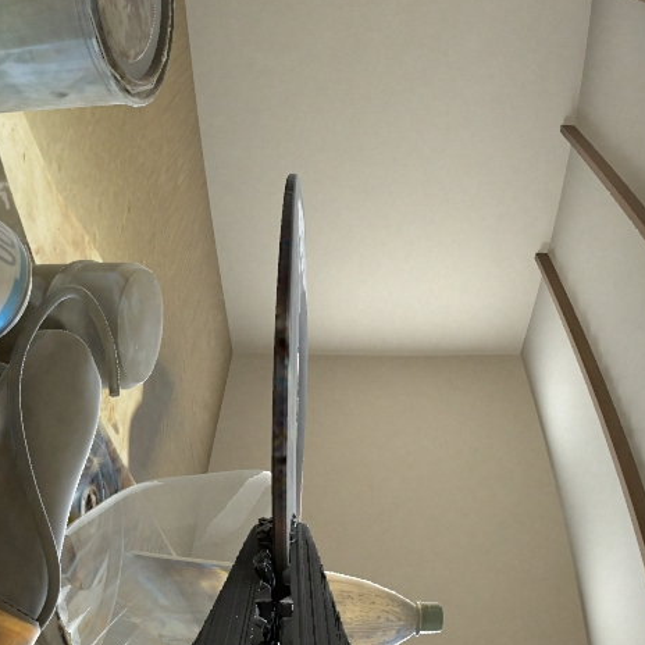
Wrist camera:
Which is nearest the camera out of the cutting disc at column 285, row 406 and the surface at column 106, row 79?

cutting disc at column 285, row 406

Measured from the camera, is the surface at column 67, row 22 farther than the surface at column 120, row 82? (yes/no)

no

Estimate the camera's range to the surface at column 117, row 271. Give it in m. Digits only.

0.287

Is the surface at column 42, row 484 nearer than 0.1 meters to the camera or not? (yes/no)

no

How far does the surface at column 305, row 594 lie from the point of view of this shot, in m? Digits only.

0.073

